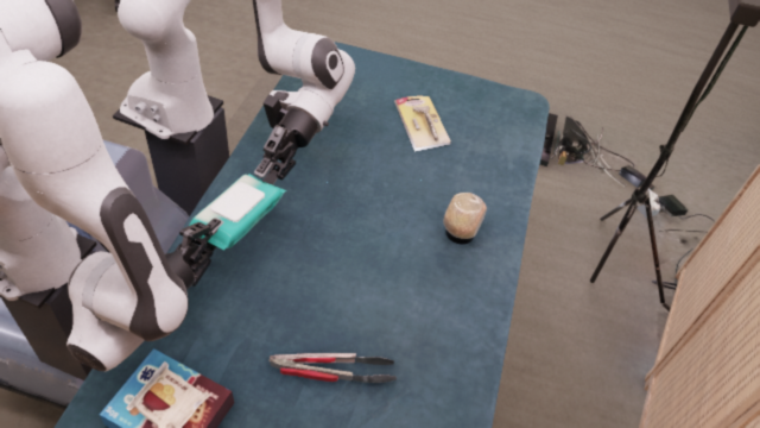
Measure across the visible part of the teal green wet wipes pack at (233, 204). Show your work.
Actual size ~ 9.3 cm
Opposite edges: (222, 192), (254, 225)
Apparent size = sqrt((254 - 222)**2 + (225 - 192)**2) = 46 px
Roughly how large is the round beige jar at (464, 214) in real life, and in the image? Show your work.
Actual size ~ 9.7 cm
Opposite edges: (454, 236), (474, 195)
Apparent size = sqrt((474 - 454)**2 + (236 - 195)**2) = 46 px
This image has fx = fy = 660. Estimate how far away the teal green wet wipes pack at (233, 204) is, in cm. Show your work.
Depth = focal length * actual size / apparent size = 660 * 9.3 / 46 = 133.4 cm
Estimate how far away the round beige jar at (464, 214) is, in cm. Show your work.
Depth = focal length * actual size / apparent size = 660 * 9.7 / 46 = 139.2 cm
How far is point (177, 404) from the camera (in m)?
1.071
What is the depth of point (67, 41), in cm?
81.8
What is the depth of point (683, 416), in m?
1.630
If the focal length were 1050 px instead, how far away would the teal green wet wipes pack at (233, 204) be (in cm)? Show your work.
Depth = focal length * actual size / apparent size = 1050 * 9.3 / 46 = 212.3 cm
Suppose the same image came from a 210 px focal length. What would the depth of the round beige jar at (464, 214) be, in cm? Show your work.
Depth = focal length * actual size / apparent size = 210 * 9.7 / 46 = 44.3 cm
